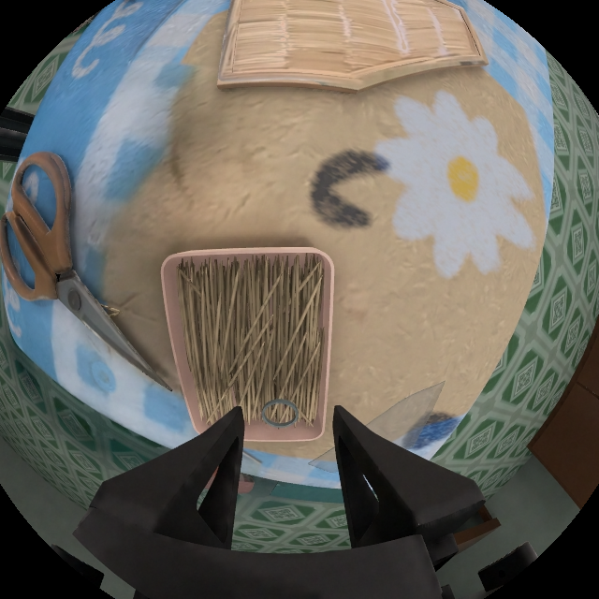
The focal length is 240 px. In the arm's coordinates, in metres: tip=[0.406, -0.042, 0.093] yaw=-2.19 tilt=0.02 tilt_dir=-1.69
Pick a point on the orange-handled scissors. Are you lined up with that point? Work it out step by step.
Orange-handled scissors: pixel (48, 251)
Going straight down, the gripper lands at: (287, 387)
Offset right in the picture ≈ -0.160 m
Offset up in the picture ≈ 0.086 m
Picture right, in the arm's axes = (cos(yaw), sin(yaw)) = (cos(-2.19), sin(-2.19)) = (-0.580, -0.814)
Picture up, in the arm's axes = (-sin(yaw), cos(yaw)) = (0.814, -0.580)
Move = offset right × picture right + offset up × picture up = -0.160 × (-0.580, -0.814) + 0.086 × (0.814, -0.580) = (0.163, 0.080) m
Target = tip + move = (0.406, -0.042) + (0.163, 0.080) = (0.569, 0.038) m
Length of the move = √(0.163² + 0.080²) = 0.182 m
Lined up (within 0.02 m)? 0.182 ≥ 0.02, so no
